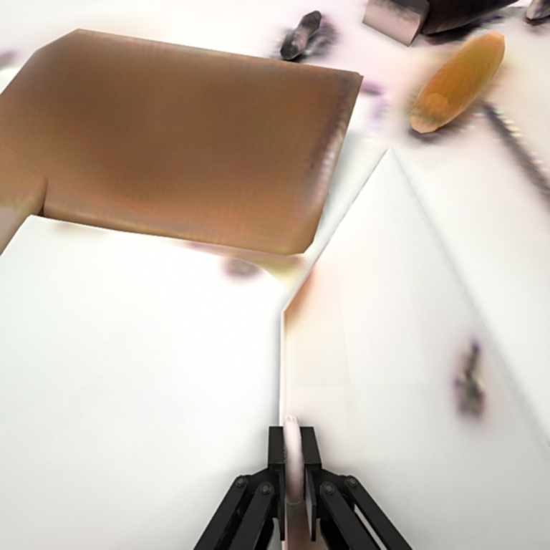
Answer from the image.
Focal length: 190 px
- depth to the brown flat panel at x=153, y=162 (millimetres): 160
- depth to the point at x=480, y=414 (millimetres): 117
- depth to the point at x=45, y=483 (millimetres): 103
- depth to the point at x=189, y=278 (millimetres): 143
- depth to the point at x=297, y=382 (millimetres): 117
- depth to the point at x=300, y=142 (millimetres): 151
